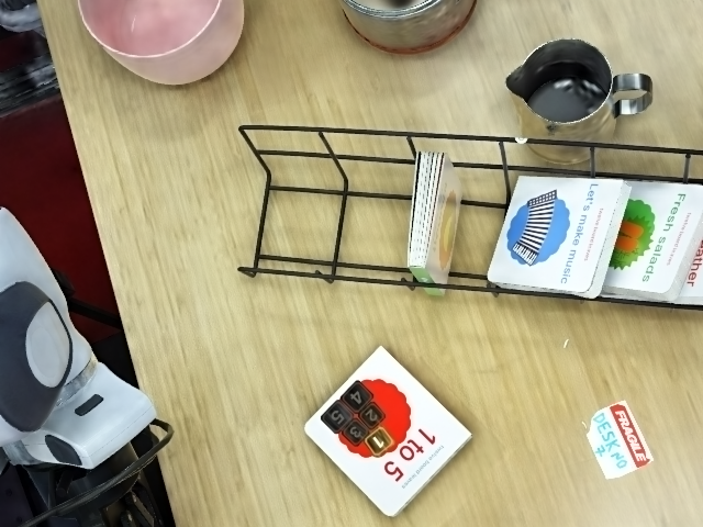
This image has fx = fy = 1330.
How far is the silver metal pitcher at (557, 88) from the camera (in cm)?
101.3
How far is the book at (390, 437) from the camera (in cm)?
103.3
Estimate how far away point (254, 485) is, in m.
1.052
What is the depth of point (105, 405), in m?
0.911
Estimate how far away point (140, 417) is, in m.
0.909
